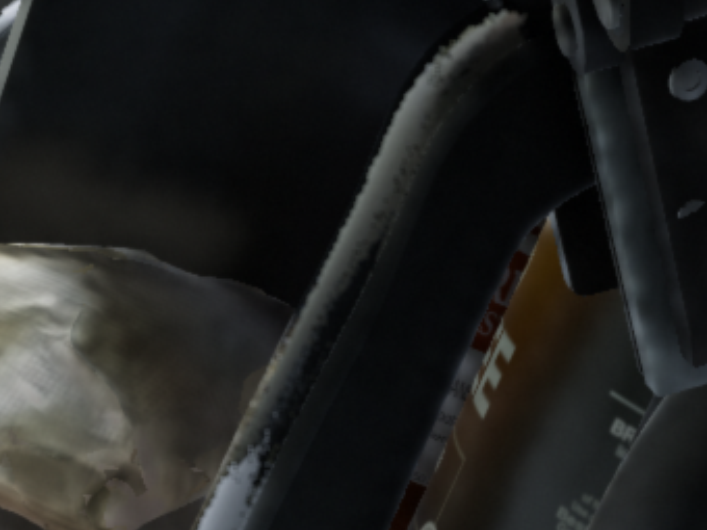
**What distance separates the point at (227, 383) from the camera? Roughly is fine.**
~48cm.

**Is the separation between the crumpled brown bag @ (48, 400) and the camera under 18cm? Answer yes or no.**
No.

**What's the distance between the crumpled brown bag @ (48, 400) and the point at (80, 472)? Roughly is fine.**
~2cm.

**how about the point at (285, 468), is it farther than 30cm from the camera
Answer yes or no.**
No.

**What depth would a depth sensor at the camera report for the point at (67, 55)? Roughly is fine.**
~54cm.

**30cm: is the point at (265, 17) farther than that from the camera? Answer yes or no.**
Yes.

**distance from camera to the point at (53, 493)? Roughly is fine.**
~43cm.

